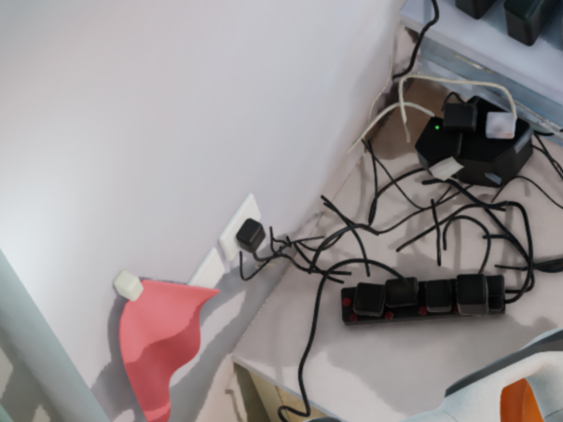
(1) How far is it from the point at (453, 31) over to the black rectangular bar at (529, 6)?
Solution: 16 centimeters
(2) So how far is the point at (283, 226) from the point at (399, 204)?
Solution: 23 centimeters
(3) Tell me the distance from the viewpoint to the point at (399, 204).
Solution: 386 centimeters
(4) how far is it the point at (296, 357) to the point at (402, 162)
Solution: 37 centimeters
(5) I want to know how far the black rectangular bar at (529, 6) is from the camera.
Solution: 358 centimeters
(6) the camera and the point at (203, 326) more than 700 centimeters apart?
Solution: no
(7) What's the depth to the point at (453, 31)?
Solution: 370 centimeters
